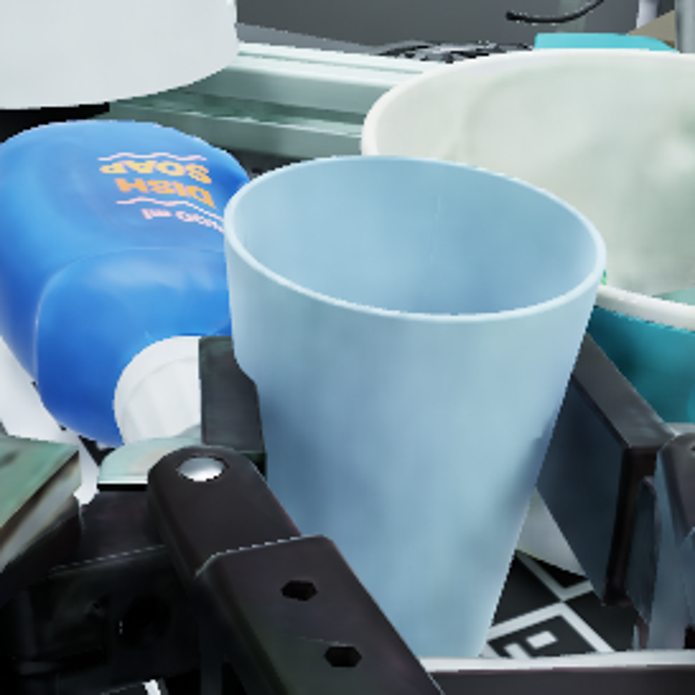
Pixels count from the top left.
Q1. Vertical offset of the blue bottle located at [120, 197] w.r.t. gripper axis, tool frame. Report lengths in m.
A1. Up: 0.005 m.

Q2. how far is the blue bottle located at [120, 197] in front of gripper along the direction its pointing
Report lengths in m.
A2. Roughly 0.088 m.

Q3. lateral offset of the blue bottle located at [120, 197] from the end effector's fingertips. Report lengths in m.
A3. Left: 0.042 m.

